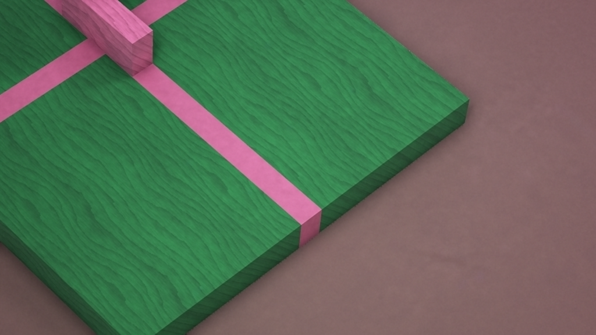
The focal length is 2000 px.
1. What's the length of the vector from the spot at pixel (x=471, y=121) to the spot at pixel (x=13, y=38) in centimeters?
Somewhere around 24.2 cm.
2. i need the depth for the spot at pixel (x=478, y=236)
Give it in centimeters.
It's 100.2 cm away.
3. From the camera, how far is the spot at pixel (x=13, y=38) in centimeters?
I'd say 103.5 cm.
4. Is the camera more than 80 cm away from the spot at pixel (x=471, y=121)?
Yep
